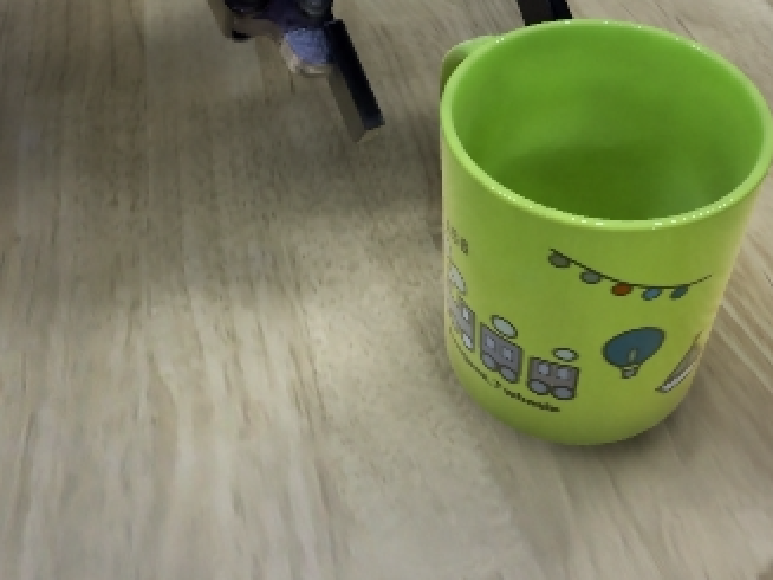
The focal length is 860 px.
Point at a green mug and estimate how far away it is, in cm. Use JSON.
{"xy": [540, 185], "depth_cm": 29.1}
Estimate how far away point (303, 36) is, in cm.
26.9
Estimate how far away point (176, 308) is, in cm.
29.6
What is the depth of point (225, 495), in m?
0.249
